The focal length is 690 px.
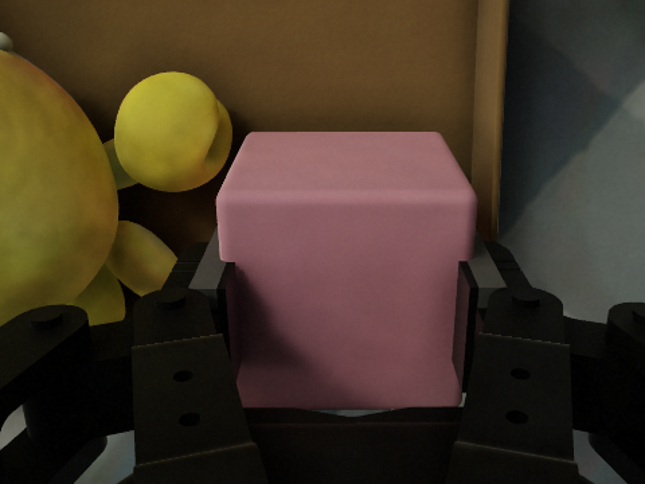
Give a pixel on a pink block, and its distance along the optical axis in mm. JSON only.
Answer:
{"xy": [294, 226], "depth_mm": 129}

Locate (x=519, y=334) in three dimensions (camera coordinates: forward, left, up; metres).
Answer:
(0.104, -0.030, -0.014)

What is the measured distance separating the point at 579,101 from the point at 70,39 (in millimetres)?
133

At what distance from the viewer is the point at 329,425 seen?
8.6 centimetres

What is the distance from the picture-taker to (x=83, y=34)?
0.18m

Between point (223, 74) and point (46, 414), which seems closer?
point (46, 414)

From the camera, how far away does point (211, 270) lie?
12.8cm

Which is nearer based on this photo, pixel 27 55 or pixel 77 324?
pixel 77 324

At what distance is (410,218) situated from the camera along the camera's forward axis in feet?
0.42

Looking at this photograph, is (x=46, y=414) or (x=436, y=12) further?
(x=436, y=12)

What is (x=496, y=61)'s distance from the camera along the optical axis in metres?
0.16

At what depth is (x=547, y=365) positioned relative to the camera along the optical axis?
0.284 feet

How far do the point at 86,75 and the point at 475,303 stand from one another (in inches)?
4.66

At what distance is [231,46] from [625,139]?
10.9 cm

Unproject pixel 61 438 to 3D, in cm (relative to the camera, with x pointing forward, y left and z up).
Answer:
(11.1, 4.1, -3.1)

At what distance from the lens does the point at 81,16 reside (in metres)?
0.17

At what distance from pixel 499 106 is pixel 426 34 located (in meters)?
0.03

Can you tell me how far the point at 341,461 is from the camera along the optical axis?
0.08 meters
